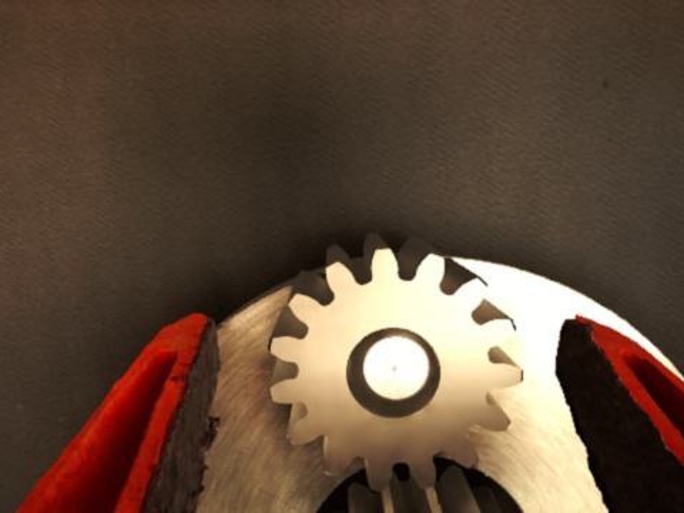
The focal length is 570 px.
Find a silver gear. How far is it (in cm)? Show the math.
Location: (327, 396)
Edge pixels: (279, 314), (510, 419)
Size in the image = sqrt((510 - 279)^2 + (419 - 314)^2) = 254 px
Actual size: about 4.4 cm
Depth = focal length * actual size / size in the image = 570 * 4.4 / 254 = 9.9 cm
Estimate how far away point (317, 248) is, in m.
0.126
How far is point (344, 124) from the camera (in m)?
0.122
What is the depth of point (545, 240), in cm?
12.3
